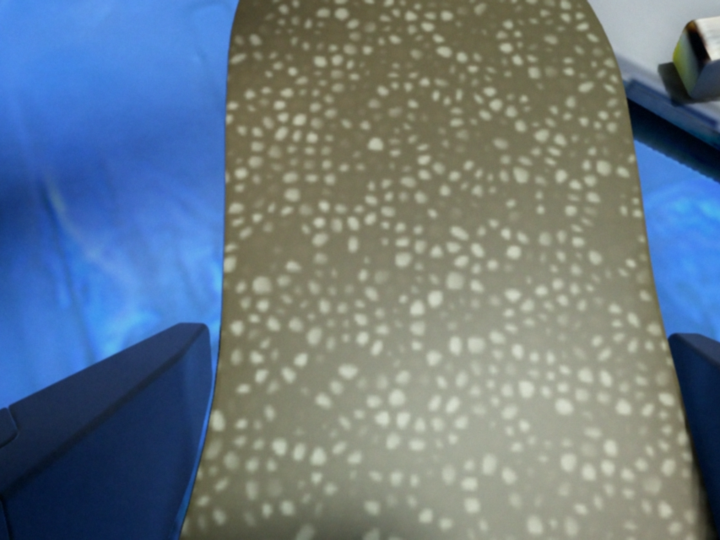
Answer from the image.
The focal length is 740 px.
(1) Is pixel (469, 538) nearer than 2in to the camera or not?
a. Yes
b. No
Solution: b.
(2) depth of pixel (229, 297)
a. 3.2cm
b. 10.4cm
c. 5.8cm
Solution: b.
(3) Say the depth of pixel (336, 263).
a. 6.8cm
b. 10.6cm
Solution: b.
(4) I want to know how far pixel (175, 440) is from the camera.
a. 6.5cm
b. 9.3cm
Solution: b.
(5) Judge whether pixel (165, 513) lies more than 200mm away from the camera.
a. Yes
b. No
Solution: b.
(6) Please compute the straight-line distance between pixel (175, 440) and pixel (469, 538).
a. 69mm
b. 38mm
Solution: b.
